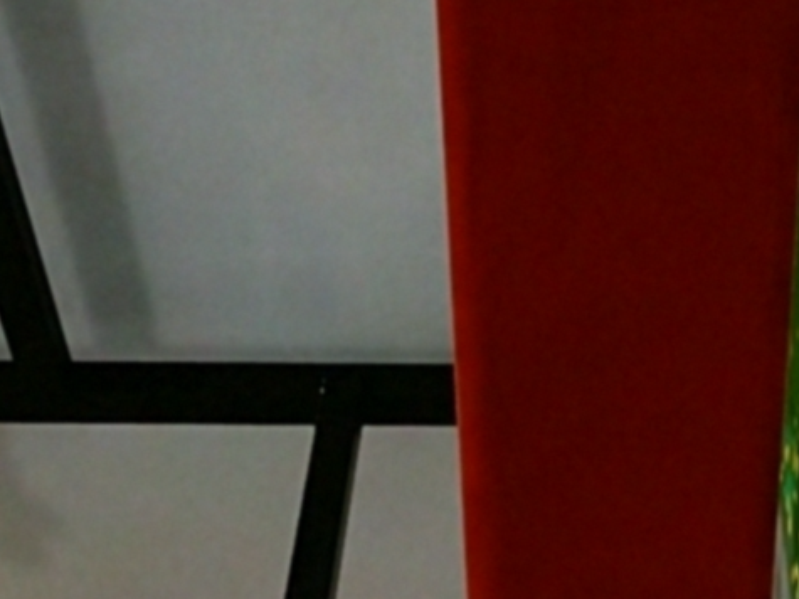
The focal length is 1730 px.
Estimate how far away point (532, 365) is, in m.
0.117
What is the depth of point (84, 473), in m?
0.878
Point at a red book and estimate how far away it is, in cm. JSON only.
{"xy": [666, 113], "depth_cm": 10.7}
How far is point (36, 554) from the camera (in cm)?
92.2
